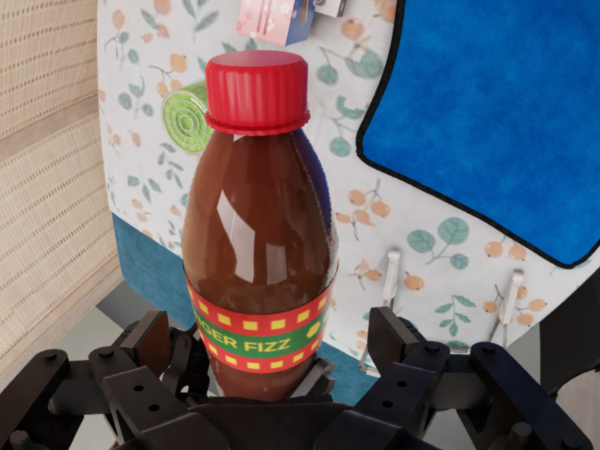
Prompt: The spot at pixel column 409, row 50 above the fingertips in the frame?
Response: Yes.

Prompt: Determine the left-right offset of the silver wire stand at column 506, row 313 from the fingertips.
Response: It's 26.6 cm to the right.

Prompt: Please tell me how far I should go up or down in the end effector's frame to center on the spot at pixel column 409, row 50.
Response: Shift 17.5 cm up.

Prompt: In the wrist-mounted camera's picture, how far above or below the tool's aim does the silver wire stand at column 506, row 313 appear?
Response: Go 8.0 cm down.

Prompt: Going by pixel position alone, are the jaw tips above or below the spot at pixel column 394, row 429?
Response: The jaw tips appear above the spot at pixel column 394, row 429 in the photo.

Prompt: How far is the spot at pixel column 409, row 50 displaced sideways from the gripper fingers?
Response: Looks like 12.2 cm to the right.

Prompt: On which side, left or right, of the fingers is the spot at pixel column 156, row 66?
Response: Left, I think.

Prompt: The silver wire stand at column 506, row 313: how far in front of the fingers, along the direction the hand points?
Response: Close to 15.9 cm.

